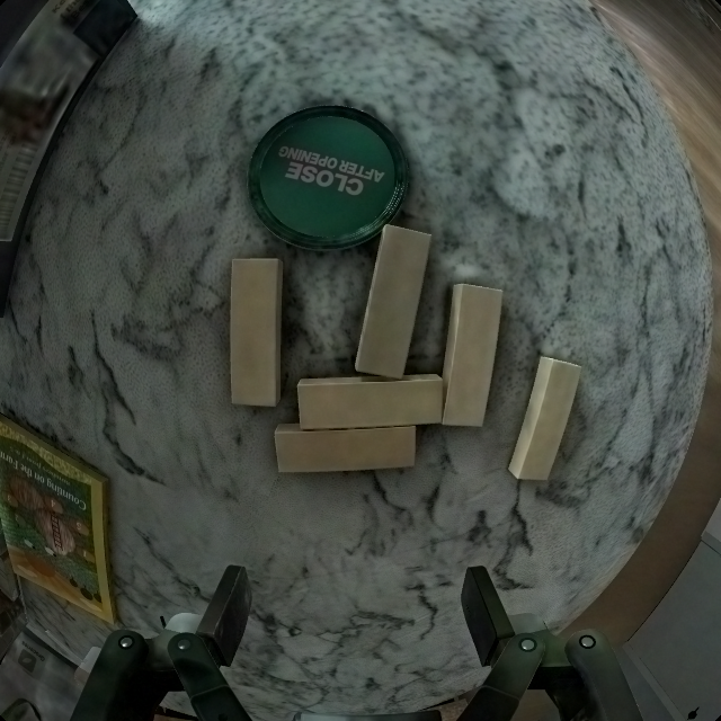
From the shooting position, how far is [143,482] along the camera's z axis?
19.5cm

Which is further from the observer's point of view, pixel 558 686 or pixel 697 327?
pixel 697 327

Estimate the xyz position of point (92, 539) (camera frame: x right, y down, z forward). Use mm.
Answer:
(-212, 141, 193)

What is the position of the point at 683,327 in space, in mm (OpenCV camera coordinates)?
(262, -27, 196)

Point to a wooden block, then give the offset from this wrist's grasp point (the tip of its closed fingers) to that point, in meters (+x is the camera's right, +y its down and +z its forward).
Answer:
[471,334], offset (0.059, -0.100, 0.046)

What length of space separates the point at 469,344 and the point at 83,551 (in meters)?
0.333

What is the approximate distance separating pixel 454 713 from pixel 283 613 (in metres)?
0.412

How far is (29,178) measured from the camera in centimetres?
14.2

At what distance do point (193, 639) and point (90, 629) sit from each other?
0.373 meters

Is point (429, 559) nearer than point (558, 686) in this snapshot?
No

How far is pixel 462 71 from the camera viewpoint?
0.161 metres

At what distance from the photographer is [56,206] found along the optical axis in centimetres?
16.1

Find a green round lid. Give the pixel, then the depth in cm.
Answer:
(326,170), 16.6 cm

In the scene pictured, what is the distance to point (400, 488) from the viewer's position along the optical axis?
0.202m

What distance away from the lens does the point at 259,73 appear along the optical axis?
0.513ft

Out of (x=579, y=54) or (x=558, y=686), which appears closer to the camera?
(x=558, y=686)

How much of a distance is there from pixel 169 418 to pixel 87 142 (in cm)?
20.3

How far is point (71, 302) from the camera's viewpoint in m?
0.173

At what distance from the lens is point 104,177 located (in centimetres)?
16.1
